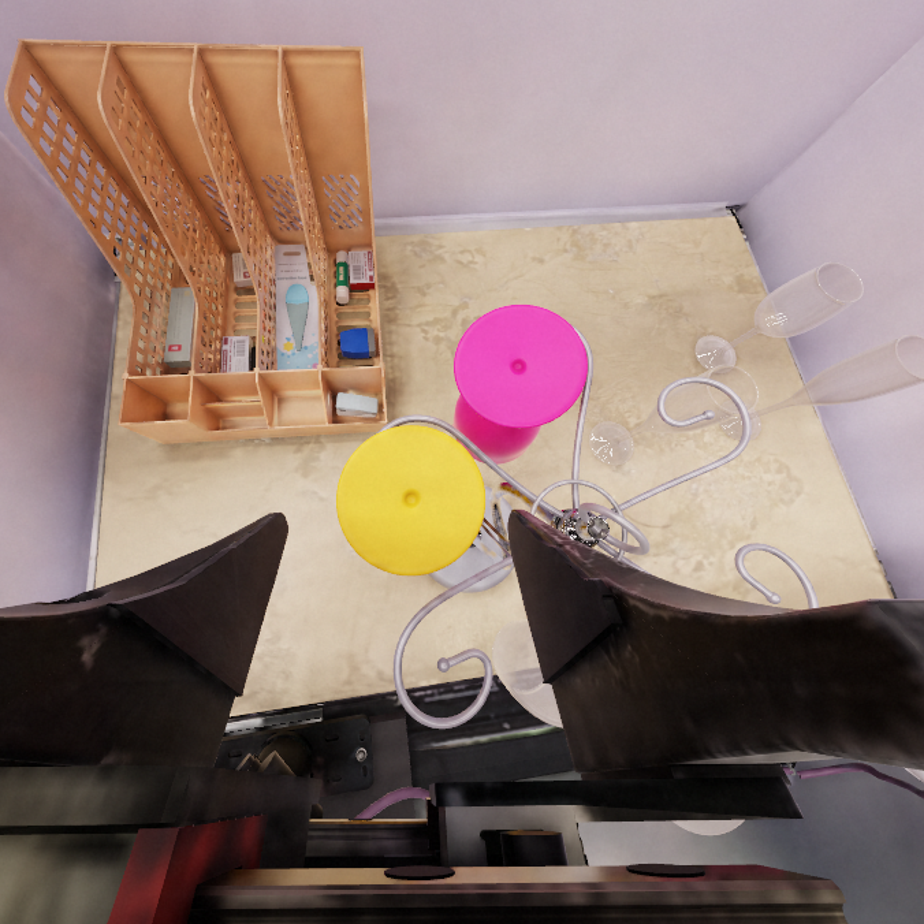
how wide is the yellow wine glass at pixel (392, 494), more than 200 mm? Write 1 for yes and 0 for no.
0

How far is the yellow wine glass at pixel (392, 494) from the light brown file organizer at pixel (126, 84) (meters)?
0.515 m

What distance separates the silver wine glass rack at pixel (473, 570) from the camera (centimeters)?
48.8 cm

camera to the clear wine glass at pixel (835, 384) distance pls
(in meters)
0.438 m

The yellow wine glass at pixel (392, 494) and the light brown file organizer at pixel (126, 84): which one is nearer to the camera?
the yellow wine glass

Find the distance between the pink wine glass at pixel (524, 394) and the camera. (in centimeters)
21.2 cm

